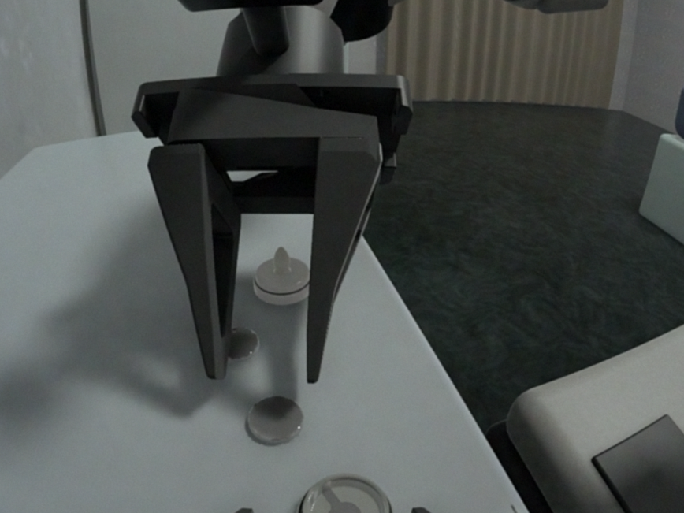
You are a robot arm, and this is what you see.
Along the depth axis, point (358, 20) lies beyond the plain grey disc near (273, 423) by 5.2 cm.
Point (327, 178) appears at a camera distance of 12.7 cm.
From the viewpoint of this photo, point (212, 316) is 13.2 cm away.
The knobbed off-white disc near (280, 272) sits 20.2 cm from the camera.
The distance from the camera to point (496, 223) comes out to 123.6 cm.
